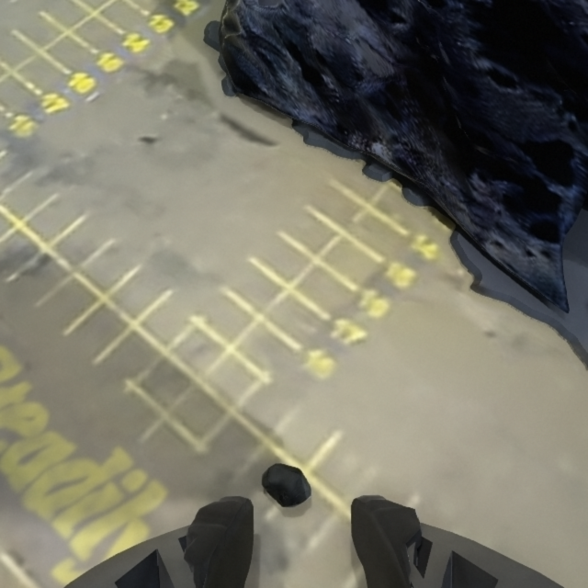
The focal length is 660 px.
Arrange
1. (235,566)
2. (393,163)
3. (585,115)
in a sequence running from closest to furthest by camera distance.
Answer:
(235,566)
(585,115)
(393,163)

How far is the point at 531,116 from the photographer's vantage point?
134mm

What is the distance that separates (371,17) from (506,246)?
0.192 ft

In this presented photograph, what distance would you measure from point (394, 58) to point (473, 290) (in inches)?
2.18

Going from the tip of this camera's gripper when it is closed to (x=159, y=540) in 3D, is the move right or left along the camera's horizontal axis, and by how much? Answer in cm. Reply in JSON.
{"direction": "left", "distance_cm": 1.9}

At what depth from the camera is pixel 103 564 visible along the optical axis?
3.36 inches

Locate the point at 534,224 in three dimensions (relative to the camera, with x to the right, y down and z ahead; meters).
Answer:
(0.053, -0.015, 0.145)

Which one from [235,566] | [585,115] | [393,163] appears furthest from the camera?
[393,163]

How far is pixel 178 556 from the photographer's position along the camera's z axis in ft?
0.288

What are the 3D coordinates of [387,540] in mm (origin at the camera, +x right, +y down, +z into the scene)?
(13, 35, 93)

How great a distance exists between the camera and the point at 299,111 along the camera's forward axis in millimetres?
168

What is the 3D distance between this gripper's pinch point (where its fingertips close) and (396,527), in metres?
0.030

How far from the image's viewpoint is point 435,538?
9.4cm

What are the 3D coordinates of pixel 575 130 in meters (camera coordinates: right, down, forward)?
(0.057, -0.033, 0.132)

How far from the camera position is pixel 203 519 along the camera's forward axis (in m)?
0.099

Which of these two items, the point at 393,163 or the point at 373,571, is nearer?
the point at 373,571

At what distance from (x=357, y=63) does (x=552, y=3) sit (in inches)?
1.72

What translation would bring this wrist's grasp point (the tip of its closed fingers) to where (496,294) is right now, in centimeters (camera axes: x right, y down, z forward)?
(4.8, -4.5, 3.4)

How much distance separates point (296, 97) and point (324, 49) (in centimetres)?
1.6

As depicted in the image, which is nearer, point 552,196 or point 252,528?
point 252,528

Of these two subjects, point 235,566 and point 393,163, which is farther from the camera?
point 393,163

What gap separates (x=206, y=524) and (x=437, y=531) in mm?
34

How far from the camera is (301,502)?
0.416 feet

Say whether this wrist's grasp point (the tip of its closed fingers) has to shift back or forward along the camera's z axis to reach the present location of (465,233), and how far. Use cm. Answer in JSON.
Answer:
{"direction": "forward", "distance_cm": 4.0}

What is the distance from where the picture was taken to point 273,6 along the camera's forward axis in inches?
6.13

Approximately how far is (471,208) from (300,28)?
5.8 cm

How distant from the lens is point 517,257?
150 mm
